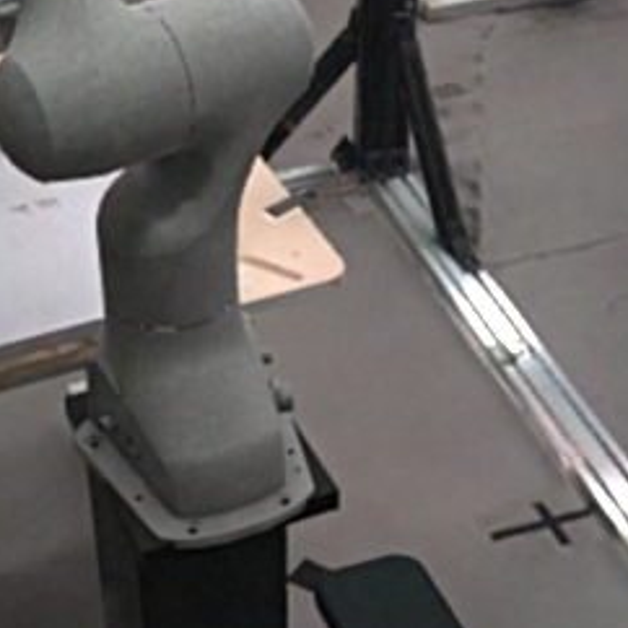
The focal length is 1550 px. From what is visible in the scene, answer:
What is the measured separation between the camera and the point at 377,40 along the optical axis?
2.648m

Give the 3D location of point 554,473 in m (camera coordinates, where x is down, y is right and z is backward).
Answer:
(0.226, 0.340, -2.222)

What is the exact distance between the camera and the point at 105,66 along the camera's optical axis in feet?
3.479

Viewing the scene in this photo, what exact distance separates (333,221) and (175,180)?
155.2cm

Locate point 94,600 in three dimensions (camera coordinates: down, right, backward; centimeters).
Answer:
(37.6, -28.7, -202.7)

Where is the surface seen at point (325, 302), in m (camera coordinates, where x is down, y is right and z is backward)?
(-0.019, 0.019, -2.535)

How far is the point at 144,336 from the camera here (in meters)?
1.215

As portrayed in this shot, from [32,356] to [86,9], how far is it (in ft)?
1.552

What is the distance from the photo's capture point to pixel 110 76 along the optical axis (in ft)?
3.478

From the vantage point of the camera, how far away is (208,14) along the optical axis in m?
1.105

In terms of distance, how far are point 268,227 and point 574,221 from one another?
120.2cm

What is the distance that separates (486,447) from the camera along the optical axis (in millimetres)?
2264

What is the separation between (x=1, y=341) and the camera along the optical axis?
144.4 centimetres

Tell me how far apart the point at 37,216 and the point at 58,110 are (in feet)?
1.874

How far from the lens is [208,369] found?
1.226 metres

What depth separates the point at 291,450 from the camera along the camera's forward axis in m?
1.295
